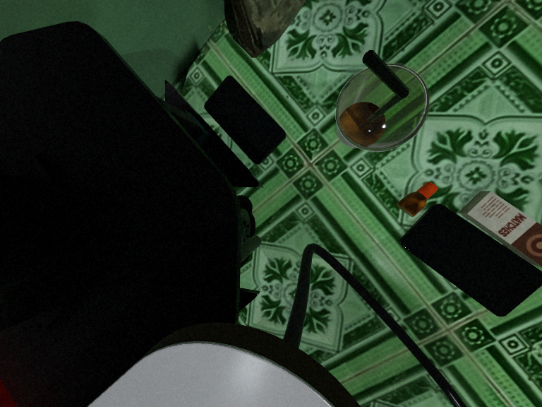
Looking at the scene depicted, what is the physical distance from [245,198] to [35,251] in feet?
0.92

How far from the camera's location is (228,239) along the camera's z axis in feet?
0.70

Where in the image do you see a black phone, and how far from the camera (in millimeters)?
(458,254), 376 millimeters

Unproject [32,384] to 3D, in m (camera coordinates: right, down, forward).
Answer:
(-0.371, 0.281, 0.310)

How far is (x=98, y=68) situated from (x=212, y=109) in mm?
258

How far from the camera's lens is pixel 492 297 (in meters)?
0.37

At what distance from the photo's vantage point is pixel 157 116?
0.739 feet

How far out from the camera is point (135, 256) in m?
0.24

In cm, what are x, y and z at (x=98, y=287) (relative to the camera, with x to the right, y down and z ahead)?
(-22.7, 11.0, 26.3)

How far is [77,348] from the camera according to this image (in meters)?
0.28

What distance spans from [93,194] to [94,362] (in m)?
0.23

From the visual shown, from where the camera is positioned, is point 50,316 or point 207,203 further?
point 50,316

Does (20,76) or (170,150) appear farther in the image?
(20,76)

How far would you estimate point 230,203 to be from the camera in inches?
8.25

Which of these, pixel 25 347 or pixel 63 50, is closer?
pixel 63 50

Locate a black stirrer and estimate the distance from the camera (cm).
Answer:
(383, 75), 15.8 cm

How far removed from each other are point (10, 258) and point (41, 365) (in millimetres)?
243

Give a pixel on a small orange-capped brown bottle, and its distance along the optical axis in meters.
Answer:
[416,203], 0.367 meters

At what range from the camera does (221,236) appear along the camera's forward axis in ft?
0.70

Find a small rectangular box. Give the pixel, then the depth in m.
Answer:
(511, 229), 0.345 m

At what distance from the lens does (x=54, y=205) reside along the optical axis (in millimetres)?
253
